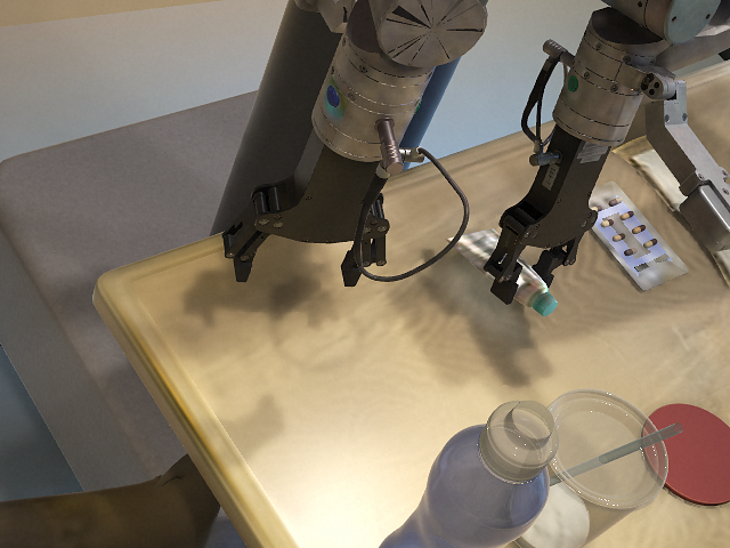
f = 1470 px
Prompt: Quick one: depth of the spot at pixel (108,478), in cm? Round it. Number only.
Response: 161

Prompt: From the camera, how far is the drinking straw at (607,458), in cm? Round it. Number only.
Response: 97

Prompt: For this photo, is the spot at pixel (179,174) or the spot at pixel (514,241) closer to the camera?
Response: spot at pixel (514,241)

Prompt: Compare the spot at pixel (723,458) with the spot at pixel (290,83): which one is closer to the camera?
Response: spot at pixel (723,458)

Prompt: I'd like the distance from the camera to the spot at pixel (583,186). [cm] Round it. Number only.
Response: 111

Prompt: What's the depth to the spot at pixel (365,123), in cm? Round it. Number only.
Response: 85

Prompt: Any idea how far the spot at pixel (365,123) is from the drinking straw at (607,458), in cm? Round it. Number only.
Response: 29

